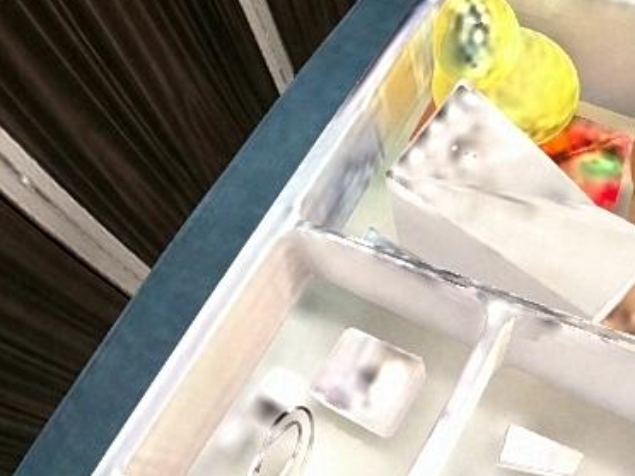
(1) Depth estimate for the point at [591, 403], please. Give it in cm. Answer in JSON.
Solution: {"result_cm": 9.8}
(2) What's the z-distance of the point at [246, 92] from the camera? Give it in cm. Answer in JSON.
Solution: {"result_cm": 90.3}
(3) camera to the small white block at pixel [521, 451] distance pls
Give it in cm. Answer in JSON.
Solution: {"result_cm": 9.0}
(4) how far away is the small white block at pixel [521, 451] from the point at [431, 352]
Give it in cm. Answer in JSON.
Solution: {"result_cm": 3.1}
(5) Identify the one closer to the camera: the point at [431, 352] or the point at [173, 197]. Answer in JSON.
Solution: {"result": "point at [431, 352]"}
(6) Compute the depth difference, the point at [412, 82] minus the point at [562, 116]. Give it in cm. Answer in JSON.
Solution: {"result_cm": 3.0}
